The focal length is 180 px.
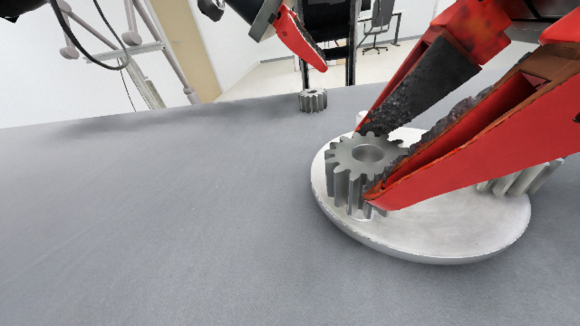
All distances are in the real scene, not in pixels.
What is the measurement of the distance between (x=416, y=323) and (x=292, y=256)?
0.06 m

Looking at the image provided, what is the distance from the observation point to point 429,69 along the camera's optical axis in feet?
0.28

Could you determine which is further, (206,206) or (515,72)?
(206,206)

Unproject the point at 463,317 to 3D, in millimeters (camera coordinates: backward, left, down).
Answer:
(-80, -75, 67)

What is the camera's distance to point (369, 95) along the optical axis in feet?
0.95

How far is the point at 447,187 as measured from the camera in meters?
0.06

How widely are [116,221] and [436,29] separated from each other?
25.1 centimetres

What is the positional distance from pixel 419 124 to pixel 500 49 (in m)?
0.14

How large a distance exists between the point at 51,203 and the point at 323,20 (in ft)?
2.16

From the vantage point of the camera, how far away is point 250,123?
27.8 centimetres

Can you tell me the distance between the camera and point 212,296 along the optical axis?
102 mm

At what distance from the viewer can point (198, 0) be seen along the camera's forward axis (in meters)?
0.17

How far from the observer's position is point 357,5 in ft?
1.61

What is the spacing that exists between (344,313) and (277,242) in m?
0.05

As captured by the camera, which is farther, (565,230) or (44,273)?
(44,273)

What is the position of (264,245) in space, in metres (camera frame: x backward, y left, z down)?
(-0.120, 0.017, 0.054)

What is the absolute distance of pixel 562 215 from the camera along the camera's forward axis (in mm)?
106

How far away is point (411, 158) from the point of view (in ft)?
0.20

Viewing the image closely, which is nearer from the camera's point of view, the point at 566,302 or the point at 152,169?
the point at 566,302

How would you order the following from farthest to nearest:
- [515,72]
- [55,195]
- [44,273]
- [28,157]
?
[28,157], [55,195], [44,273], [515,72]

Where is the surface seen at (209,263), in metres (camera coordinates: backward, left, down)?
(-0.117, 0.051, 0.063)

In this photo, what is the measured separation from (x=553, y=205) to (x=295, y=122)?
22.4 centimetres

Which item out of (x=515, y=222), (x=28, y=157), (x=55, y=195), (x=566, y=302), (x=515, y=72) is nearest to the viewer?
(x=515, y=72)
